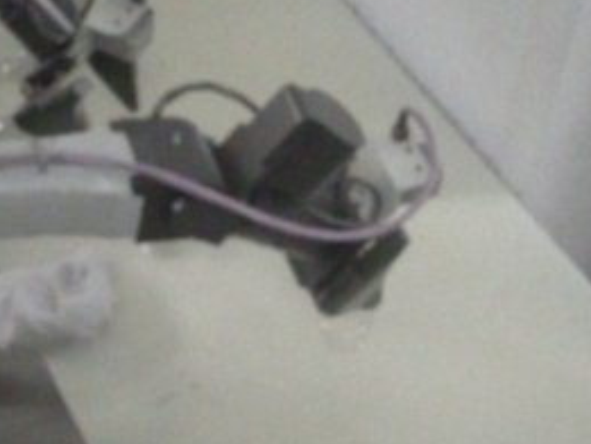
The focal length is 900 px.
In this picture, how far from the camera is the white cloth at [48, 288]? No need to be exact.
97 cm
Is it the spot at [116, 21] or the spot at [458, 191] that's farther from the camera?
the spot at [458, 191]
Using depth, how far is the spot at [367, 413] from the white cloth at [48, 288]? No need to be exact.
36 cm
Looking at this photo, is the spot at [574, 216] or the spot at [367, 413] farther from where the picture was taken?
the spot at [574, 216]
Can you see whether the spot at [229, 288] or the spot at [331, 159] is farther from the camera?
the spot at [229, 288]
distance from camera to the spot at [551, 141]? No need to be exact.
106 cm
The spot at [331, 159] from the spot at [116, 21], distance? No need to be exact.
27 cm
Say how far the spot at [458, 191] is from the spot at [229, 288]. No need to be exact.
31 cm
